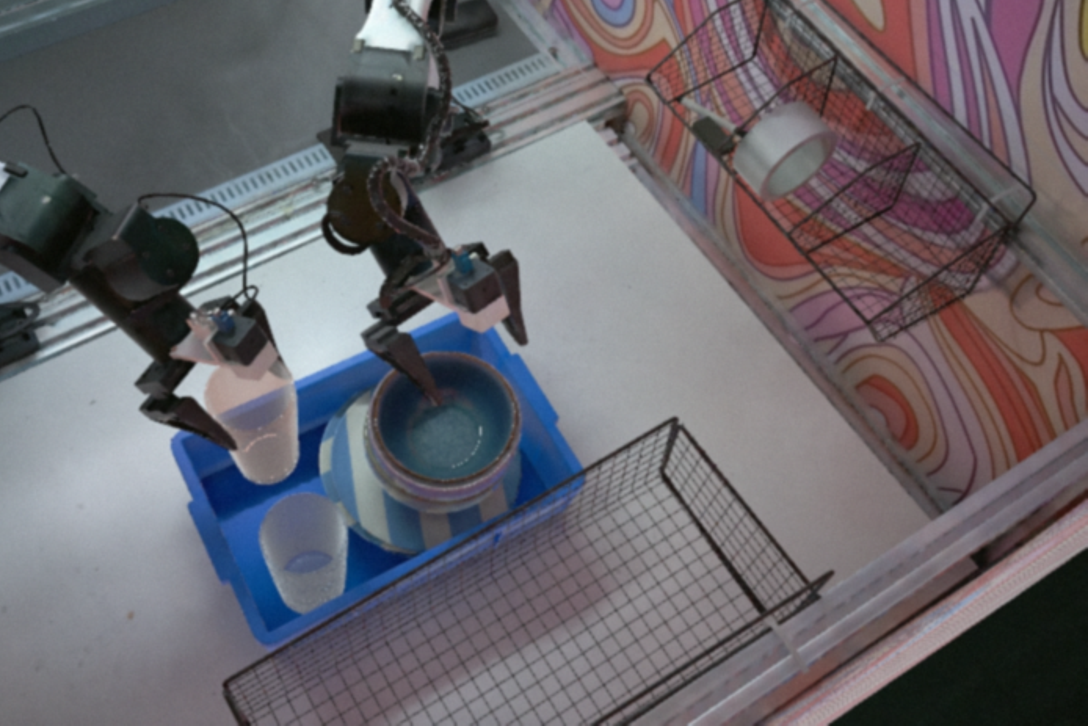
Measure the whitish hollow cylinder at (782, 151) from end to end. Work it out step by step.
True size ≈ 9.5 cm
Endpoints: (749, 185), (819, 116)
Size in the image = √((819 − 749)² + (185 − 116)²) = 98 px
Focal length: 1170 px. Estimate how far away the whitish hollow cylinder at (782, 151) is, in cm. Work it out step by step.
Distance = focal length × true size / size in the image = 1170 × 9.5 / 98 = 113.4 cm
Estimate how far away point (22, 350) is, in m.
1.319
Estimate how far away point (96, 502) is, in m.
1.240
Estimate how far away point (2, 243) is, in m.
0.946
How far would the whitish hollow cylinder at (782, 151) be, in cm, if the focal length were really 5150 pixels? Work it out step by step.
Distance = focal length × true size / size in the image = 5150 × 9.5 / 98 = 499.2 cm
